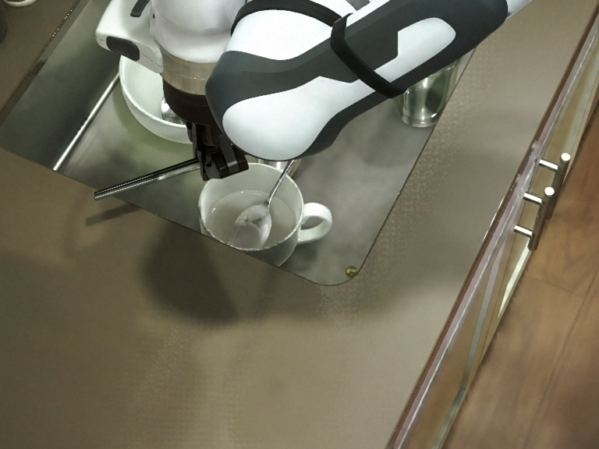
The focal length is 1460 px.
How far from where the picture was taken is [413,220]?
138.6cm

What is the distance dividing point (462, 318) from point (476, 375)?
29.36 inches

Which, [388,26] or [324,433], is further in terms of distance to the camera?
[324,433]

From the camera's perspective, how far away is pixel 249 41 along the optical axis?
104.4 cm

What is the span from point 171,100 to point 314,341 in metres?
0.260

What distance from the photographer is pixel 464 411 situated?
2274mm

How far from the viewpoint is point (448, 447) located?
2.244 metres

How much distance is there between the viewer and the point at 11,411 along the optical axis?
1282 mm

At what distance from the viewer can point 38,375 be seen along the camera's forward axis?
130.0cm

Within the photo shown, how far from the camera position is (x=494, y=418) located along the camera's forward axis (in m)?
2.270

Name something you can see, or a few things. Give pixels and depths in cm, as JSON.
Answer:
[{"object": "chopstick", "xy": [141, 184], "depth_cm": 133.3}, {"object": "spoon", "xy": [264, 224], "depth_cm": 154.9}]

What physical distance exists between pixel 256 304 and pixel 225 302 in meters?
0.029

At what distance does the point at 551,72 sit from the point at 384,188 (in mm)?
244

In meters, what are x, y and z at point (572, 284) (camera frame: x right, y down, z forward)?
(0.447, 0.099, 2.390)

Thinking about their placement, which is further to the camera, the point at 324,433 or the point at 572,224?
the point at 572,224

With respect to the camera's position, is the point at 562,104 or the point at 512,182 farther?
the point at 562,104

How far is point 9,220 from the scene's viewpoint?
4.523 feet

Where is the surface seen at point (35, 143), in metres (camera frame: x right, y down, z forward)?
(-0.285, -0.087, 1.574)
